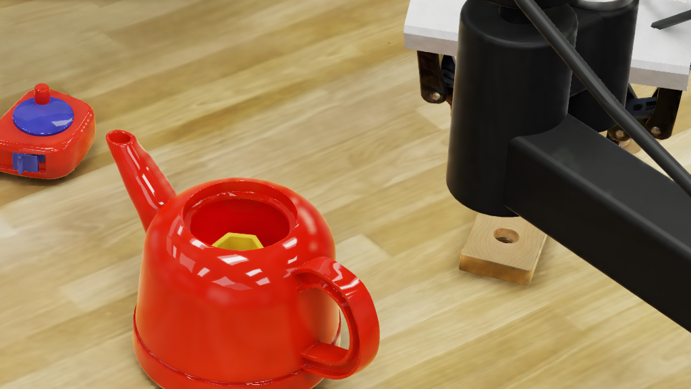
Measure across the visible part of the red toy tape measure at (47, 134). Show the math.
True span ≈ 5.5 cm
Edges: (47, 85), (47, 178)
Apparent span = 178 − 85 = 93 px
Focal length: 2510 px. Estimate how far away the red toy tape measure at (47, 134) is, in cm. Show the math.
Distance = focal length × true span / apparent span = 2510 × 5.5 / 93 = 148.4 cm
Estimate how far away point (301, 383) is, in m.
1.294
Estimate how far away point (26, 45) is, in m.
1.558
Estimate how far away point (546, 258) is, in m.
1.409
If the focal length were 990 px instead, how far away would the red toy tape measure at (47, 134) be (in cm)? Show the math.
Distance = focal length × true span / apparent span = 990 × 5.5 / 93 = 58.5 cm
